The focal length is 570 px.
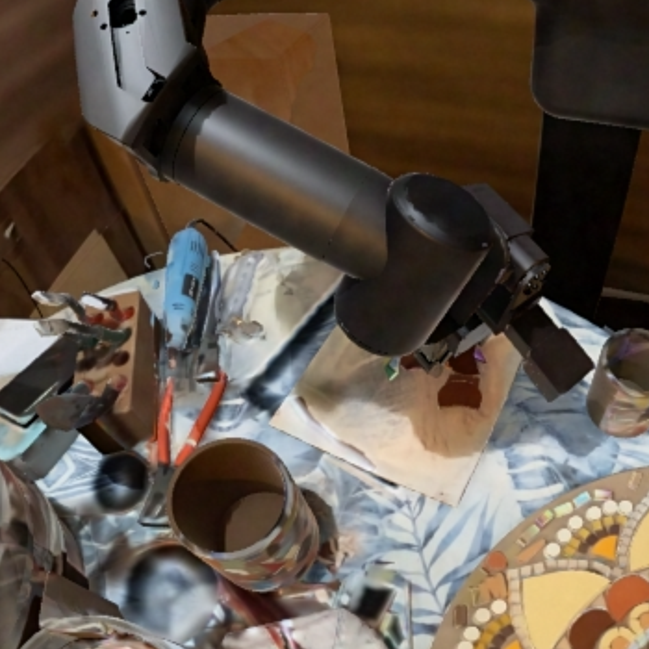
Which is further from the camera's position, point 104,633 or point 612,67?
point 612,67

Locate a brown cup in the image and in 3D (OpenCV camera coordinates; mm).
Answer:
(254, 505), at (-74, 187, 569)

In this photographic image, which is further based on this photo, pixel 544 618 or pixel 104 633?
pixel 544 618

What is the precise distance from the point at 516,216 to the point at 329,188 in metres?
0.17

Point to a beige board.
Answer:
(345, 412)

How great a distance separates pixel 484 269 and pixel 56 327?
405mm

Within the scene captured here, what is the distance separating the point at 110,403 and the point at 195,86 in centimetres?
35.4

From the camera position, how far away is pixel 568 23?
17.50 inches

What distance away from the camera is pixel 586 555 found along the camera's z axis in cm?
46.9

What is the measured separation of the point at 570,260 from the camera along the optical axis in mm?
914

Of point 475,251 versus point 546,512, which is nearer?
point 475,251

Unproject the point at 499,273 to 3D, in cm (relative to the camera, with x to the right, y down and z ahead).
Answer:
(12.8, -3.7, 40.4)

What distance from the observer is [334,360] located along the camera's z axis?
0.67m

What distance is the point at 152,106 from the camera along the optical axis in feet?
1.05

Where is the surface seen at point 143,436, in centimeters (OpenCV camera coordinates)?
(-20.7, 12.9, 62.5)

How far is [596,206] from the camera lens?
0.81 m

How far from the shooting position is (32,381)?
0.65 meters

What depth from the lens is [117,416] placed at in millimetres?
586

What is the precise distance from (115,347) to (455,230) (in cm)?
44.4
